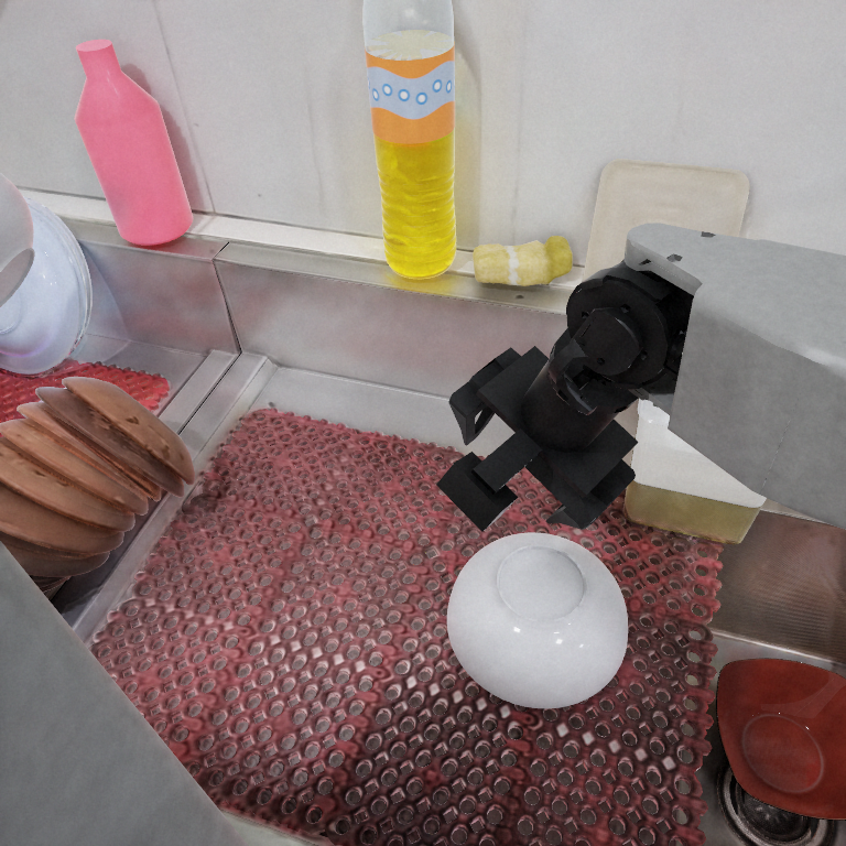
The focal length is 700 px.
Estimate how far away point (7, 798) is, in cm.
10.6
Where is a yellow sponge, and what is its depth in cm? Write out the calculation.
Pixel: (499, 262)
Edges: (473, 269), (572, 257)
Size in the image = sqrt((572 - 473)^2 + (269 - 257)^2) = 100 px
Actual size ≈ 10.8 cm
Depth = focal length * actual size / size in the image = 700 * 10.8 / 100 = 75.6 cm
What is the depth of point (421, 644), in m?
0.666
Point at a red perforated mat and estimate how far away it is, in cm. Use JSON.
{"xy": [647, 762], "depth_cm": 58.4}
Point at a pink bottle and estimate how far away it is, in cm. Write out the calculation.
Pixel: (128, 164)
Edges: (89, 155), (166, 126)
Size in the image = sqrt((166 - 89)^2 + (155 - 126)^2) = 82 px
Actual size ≈ 9.3 cm
Depth = focal length * actual size / size in the image = 700 * 9.3 / 82 = 79.4 cm
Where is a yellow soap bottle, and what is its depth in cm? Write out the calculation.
Pixel: (427, 126)
Edges: (373, 140), (454, 137)
Size in the image = sqrt((454 - 373)^2 + (140 - 137)^2) = 81 px
Actual size ≈ 8.1 cm
Depth = focal length * actual size / size in the image = 700 * 8.1 / 81 = 70.0 cm
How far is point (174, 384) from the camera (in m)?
0.955
